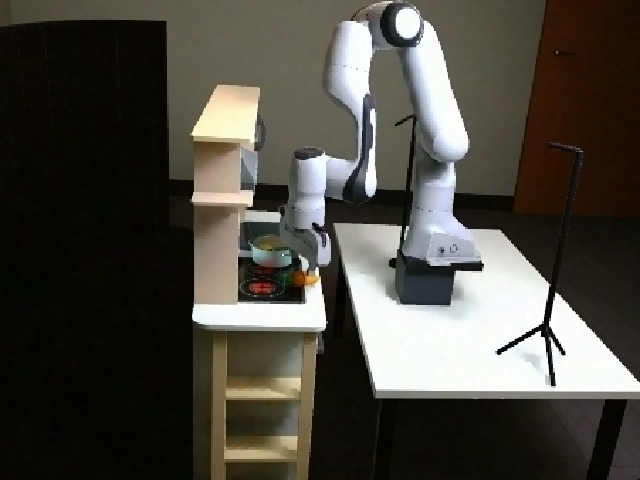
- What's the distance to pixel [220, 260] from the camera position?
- 5.0 ft
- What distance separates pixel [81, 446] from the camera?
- 6.3 ft
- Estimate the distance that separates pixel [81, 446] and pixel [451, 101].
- 4.5 ft
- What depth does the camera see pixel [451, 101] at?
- 5.7 ft
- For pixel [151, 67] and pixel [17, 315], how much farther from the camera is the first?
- 2.4 ft
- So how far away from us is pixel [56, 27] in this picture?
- 8.8 ft
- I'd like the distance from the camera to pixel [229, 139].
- 4.5 ft
